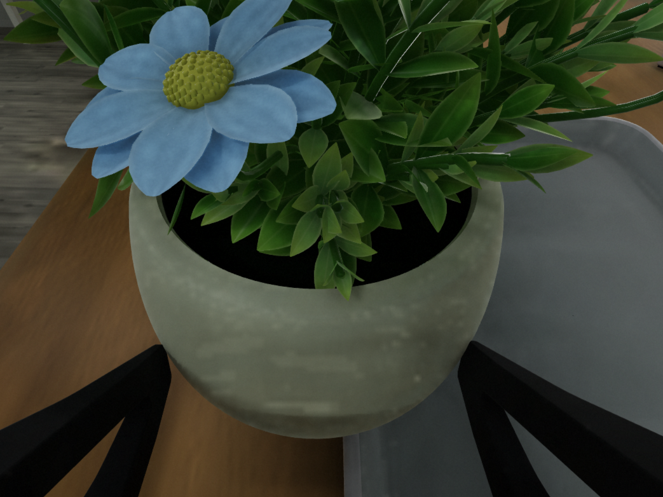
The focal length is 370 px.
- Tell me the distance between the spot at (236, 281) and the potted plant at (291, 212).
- 21 mm
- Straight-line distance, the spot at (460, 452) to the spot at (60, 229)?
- 298 mm
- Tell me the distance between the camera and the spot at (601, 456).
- 63 mm
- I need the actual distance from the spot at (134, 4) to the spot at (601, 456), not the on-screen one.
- 124 mm
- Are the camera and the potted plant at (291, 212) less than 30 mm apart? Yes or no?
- no
